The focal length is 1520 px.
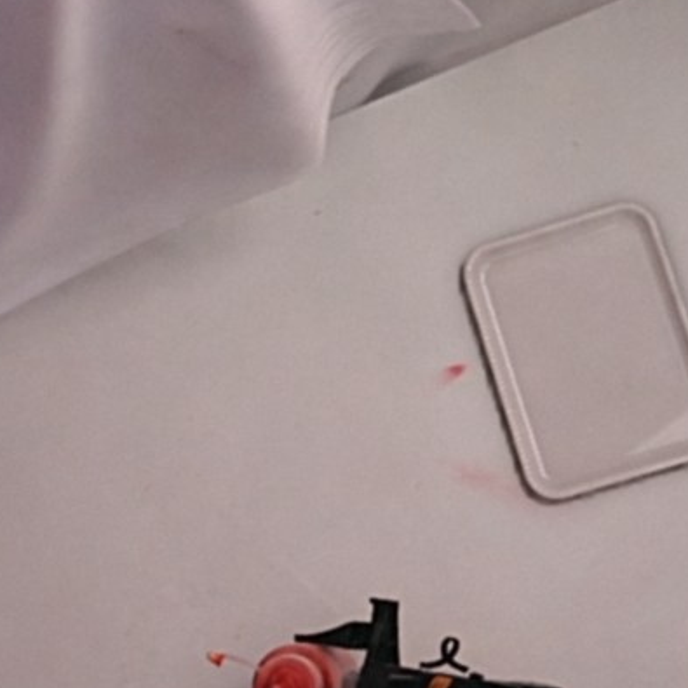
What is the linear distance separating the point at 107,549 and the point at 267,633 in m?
0.18

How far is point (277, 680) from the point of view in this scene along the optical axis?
127.0 cm

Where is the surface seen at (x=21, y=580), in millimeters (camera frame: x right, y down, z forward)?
(-324, 238, 1535)

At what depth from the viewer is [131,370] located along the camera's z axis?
1.55 metres

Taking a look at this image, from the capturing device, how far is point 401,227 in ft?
5.05

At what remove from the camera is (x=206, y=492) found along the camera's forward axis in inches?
59.92

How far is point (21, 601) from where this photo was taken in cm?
153.1

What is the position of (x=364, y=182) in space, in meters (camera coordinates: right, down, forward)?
(0.021, -0.166, 1.552)

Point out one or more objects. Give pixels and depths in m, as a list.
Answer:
- tray (582, 394): 1.477 m

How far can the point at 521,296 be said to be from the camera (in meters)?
1.50

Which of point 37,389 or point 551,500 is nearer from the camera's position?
point 551,500

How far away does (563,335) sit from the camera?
58.66 inches

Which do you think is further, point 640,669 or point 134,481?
point 134,481

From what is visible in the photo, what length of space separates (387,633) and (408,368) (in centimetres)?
29.6

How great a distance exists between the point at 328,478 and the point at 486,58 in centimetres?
45.8

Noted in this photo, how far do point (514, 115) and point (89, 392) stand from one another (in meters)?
0.52

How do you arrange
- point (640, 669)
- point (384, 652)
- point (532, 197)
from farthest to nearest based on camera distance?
point (532, 197) > point (640, 669) > point (384, 652)

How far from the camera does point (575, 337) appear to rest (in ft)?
4.88
